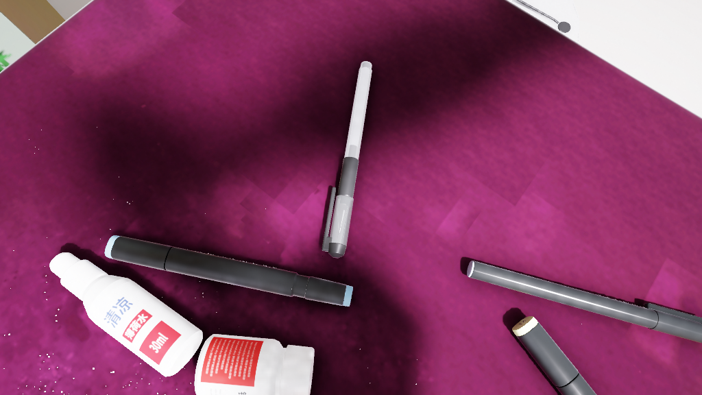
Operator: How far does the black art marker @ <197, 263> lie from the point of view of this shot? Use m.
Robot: The black art marker @ <197, 263> lies at roughly 0.239 meters from the camera.
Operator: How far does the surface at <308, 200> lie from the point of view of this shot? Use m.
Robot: The surface at <308, 200> lies at roughly 0.268 meters from the camera.
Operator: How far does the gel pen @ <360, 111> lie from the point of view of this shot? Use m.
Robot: The gel pen @ <360, 111> lies at roughly 0.278 meters from the camera.
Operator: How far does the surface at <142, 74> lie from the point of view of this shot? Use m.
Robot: The surface at <142, 74> lies at roughly 0.294 meters from the camera.
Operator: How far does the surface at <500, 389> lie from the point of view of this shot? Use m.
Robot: The surface at <500, 389> lies at roughly 0.236 meters from the camera.
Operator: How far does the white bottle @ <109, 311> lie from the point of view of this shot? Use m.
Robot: The white bottle @ <109, 311> lies at roughly 0.217 meters from the camera.
